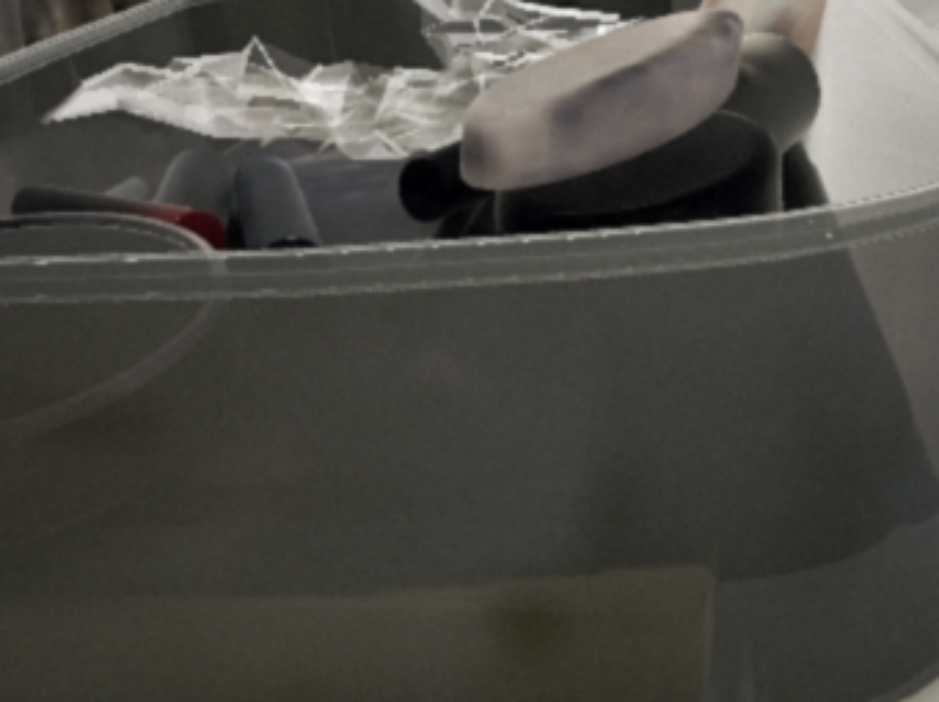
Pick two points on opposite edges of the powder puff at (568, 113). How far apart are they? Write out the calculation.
Actual size ≈ 3.8 cm
Edge pixels: (460, 154), (740, 49)
Size in the image = √((740 - 460)² + (154 - 49)²) = 299 px
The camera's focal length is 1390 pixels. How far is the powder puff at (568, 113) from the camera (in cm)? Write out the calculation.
Depth = focal length · actual size / size in the image = 1390 · 3.8 / 299 = 17.7 cm
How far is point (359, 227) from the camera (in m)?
0.23
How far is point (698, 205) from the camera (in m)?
0.17
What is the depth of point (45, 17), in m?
0.42
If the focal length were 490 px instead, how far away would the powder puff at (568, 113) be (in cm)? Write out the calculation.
Depth = focal length · actual size / size in the image = 490 · 3.8 / 299 = 6.2 cm
